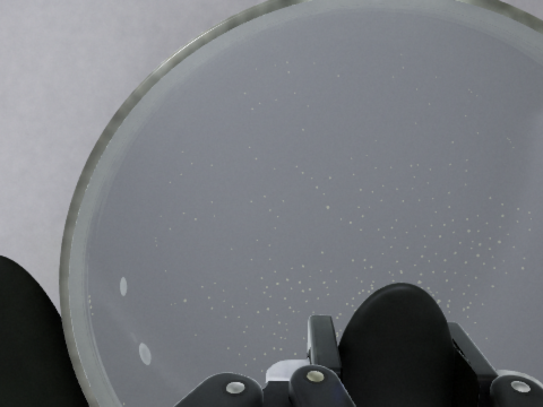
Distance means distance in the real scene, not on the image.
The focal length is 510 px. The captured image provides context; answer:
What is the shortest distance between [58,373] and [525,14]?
225 millimetres

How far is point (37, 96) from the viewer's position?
30.1 centimetres

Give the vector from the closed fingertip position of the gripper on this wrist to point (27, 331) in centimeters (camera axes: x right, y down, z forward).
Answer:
(-13.5, 0.7, 4.8)

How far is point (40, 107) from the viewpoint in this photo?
302 millimetres

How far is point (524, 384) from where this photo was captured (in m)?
0.116

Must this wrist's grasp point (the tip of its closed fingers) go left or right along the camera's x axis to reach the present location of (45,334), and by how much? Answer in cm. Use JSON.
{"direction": "left", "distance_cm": 13.0}

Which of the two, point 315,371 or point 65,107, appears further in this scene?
point 65,107

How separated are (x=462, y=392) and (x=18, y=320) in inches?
6.77

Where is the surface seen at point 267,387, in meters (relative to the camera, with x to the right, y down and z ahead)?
(-0.001, 0.045, 0.124)

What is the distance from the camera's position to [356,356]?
14.1 centimetres

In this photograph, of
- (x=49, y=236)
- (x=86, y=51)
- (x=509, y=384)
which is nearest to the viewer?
(x=509, y=384)

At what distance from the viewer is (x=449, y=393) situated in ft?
0.467

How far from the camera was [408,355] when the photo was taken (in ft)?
0.459

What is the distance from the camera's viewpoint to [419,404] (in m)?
0.143

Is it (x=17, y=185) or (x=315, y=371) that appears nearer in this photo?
(x=315, y=371)

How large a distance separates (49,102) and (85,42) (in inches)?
1.62

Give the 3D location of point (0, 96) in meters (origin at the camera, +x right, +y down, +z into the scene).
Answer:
(-0.158, -0.062, 0.302)

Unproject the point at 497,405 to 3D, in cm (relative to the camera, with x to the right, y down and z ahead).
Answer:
(5.0, 4.5, 11.1)

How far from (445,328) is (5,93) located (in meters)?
0.279

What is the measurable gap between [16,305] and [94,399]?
5.0 cm

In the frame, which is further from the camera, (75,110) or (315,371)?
(75,110)

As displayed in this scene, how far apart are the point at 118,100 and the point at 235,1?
8.8 cm

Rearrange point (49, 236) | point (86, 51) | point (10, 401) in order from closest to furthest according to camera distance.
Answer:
point (10, 401), point (86, 51), point (49, 236)

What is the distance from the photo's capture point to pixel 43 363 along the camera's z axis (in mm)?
215

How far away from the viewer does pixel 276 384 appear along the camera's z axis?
125 mm

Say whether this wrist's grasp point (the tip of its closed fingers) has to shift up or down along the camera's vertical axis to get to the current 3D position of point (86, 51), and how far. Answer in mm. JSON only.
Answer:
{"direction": "up", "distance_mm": 134}

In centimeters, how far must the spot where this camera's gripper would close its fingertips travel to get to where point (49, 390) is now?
14.3
